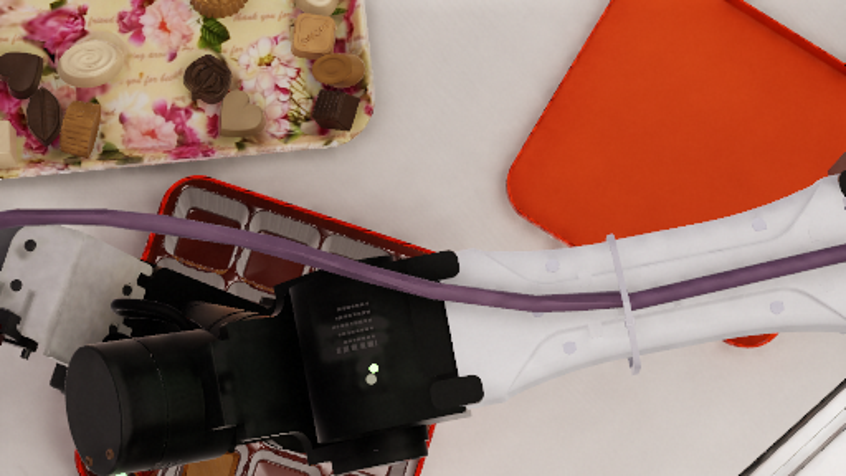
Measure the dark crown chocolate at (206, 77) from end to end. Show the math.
Actual size ≈ 2.7 cm
Edge pixels: (196, 59), (219, 100)
Size in pixels = √((219 − 196)² + (100 − 59)²) = 47 px
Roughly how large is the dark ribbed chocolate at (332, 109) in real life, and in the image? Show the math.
Actual size ≈ 2.4 cm
Edge pixels: (315, 105), (355, 116)
Size in pixels = √((355 − 315)² + (116 − 105)²) = 41 px
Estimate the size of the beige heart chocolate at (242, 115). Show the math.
Actual size ≈ 2.7 cm
Edge pixels: (242, 91), (242, 137)
Size in pixels = 137 − 91 = 46 px
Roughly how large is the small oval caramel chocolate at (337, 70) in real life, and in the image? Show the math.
Actual size ≈ 3.1 cm
Edge pixels: (312, 70), (365, 70)
Size in pixels = 365 − 312 = 53 px
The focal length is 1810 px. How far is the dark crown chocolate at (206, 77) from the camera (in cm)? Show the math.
Depth = focal length × actual size ÷ size in pixels = 1810 × 2.7 ÷ 47 = 104.0 cm
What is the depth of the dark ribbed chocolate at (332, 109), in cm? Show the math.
Depth = focal length × actual size ÷ size in pixels = 1810 × 2.4 ÷ 41 = 106.0 cm
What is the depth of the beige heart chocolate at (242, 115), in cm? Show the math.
Depth = focal length × actual size ÷ size in pixels = 1810 × 2.7 ÷ 46 = 106.2 cm
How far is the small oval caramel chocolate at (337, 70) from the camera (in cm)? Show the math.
Depth = focal length × actual size ÷ size in pixels = 1810 × 3.1 ÷ 53 = 105.9 cm
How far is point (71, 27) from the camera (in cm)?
107.4
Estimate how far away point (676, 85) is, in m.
1.11
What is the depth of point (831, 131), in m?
1.12
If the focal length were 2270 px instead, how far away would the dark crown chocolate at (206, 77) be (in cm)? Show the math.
Depth = focal length × actual size ÷ size in pixels = 2270 × 2.7 ÷ 47 = 130.4 cm
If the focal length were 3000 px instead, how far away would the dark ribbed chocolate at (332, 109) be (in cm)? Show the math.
Depth = focal length × actual size ÷ size in pixels = 3000 × 2.4 ÷ 41 = 175.6 cm
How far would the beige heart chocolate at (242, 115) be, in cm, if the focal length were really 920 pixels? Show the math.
Depth = focal length × actual size ÷ size in pixels = 920 × 2.7 ÷ 46 = 54.0 cm
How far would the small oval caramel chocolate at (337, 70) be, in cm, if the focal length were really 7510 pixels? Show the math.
Depth = focal length × actual size ÷ size in pixels = 7510 × 3.1 ÷ 53 = 439.3 cm
